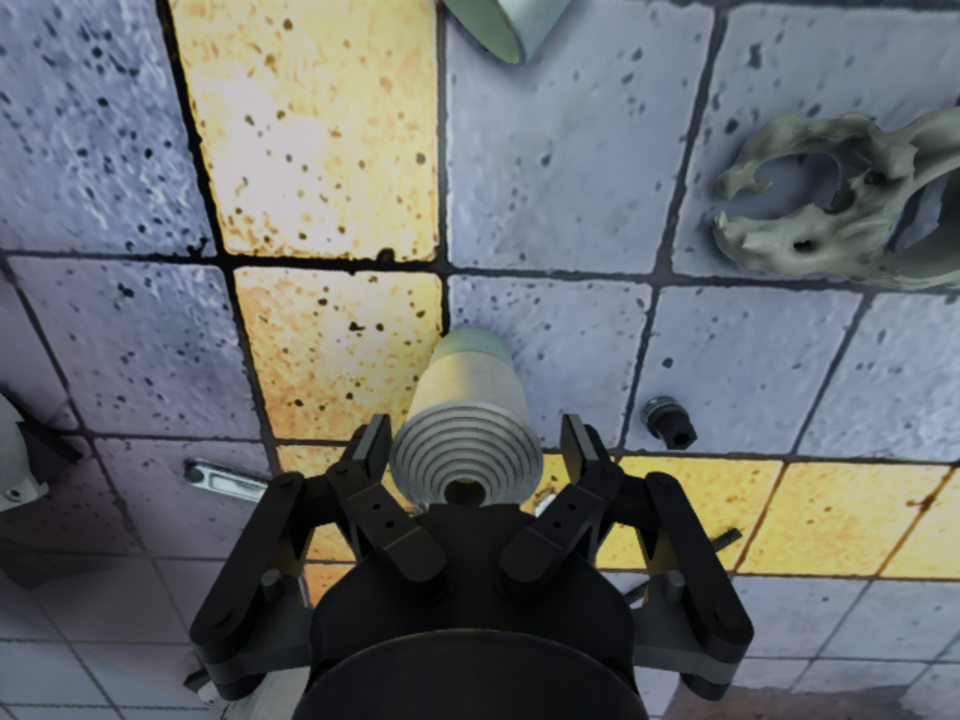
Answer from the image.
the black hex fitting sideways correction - right: 14.5cm
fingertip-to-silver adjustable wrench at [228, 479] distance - 27.3cm
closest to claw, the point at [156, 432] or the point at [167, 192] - the point at [167, 192]
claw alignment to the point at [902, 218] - right: 28.4cm / up: 9.3cm
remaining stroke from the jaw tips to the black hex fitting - 8.3cm
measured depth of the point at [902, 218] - 24.7cm
